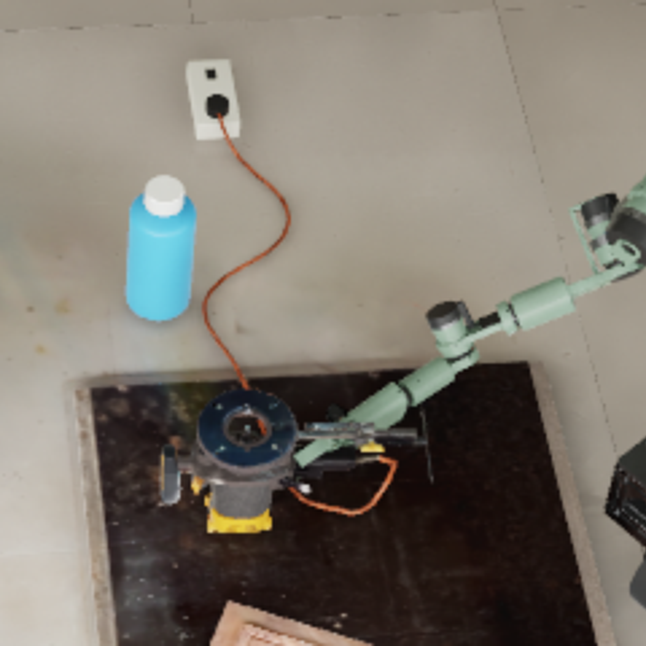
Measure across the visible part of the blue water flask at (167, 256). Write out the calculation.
True span: about 11.3 cm
Endpoints: (127, 254), (193, 258)
Span in pixels = sqrt((193 - 127)^2 + (258 - 254)^2) = 66 px
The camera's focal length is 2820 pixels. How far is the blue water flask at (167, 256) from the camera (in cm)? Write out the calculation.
Distance from the camera = focal length * true span / span in pixels = 2820 * 11.3 / 66 = 482.8 cm
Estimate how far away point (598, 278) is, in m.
4.611
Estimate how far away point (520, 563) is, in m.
4.623
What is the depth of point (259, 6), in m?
5.477
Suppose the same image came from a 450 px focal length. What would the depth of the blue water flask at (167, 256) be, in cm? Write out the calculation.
Distance from the camera = focal length * true span / span in pixels = 450 * 11.3 / 66 = 77.0 cm
